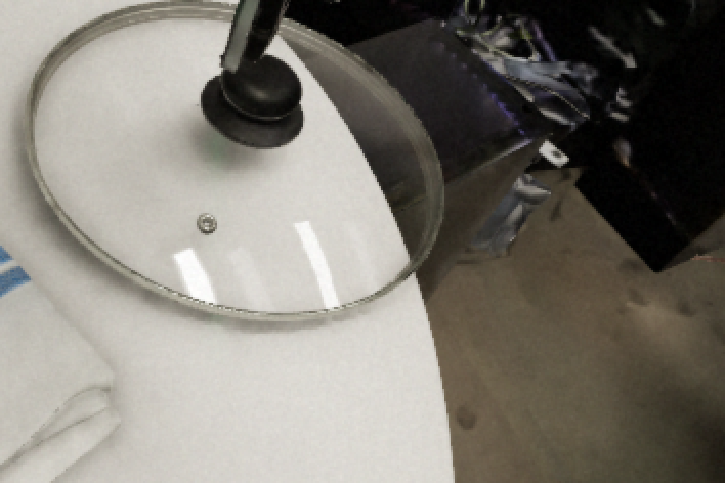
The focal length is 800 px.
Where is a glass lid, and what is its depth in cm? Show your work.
Location: (150, 148)
Edges: (24, 107), (442, 216)
Apparent size = √((442 - 24)² + (216 - 107)²) = 432 px
Actual size ≈ 23.7 cm
Distance from the camera = focal length · actual size / apparent size = 800 · 23.7 / 432 = 43.9 cm
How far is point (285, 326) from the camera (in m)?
0.40
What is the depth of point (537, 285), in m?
1.43
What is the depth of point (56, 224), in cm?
40.1
